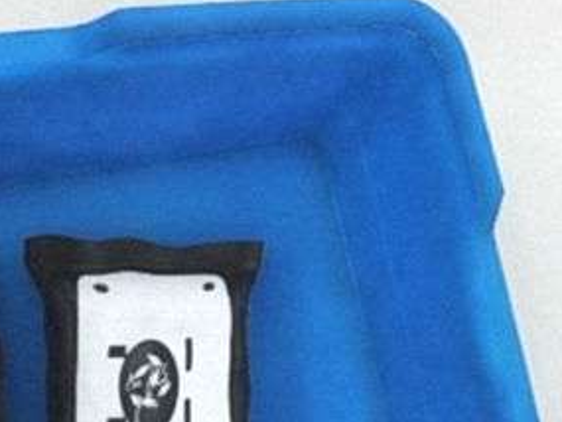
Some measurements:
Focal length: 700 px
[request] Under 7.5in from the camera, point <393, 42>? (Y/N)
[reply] N.
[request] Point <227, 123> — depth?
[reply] Approximately 10.5in.
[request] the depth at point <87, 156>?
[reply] Approximately 10.2in.
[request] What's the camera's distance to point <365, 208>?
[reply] Approximately 11.1in.
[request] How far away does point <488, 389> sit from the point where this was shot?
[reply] Approximately 9.5in.
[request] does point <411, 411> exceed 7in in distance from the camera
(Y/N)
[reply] Y.
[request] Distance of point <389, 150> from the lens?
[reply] Approximately 10.5in.
